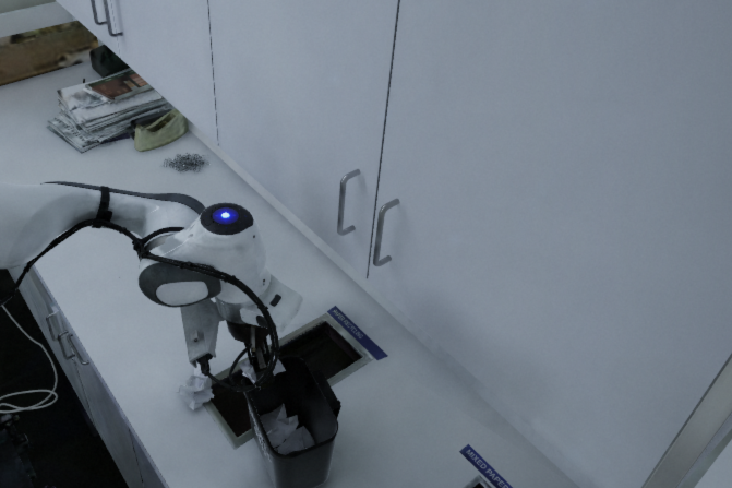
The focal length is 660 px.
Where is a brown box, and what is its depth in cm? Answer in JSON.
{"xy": [62, 51], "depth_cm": 233.2}
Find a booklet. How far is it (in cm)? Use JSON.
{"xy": [110, 87], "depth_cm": 205.1}
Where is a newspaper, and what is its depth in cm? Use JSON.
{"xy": [58, 129], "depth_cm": 203.6}
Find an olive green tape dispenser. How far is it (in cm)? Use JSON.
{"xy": [176, 118], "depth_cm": 200.9}
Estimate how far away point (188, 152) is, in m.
1.984
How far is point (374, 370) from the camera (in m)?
1.384
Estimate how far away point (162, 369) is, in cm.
136.8
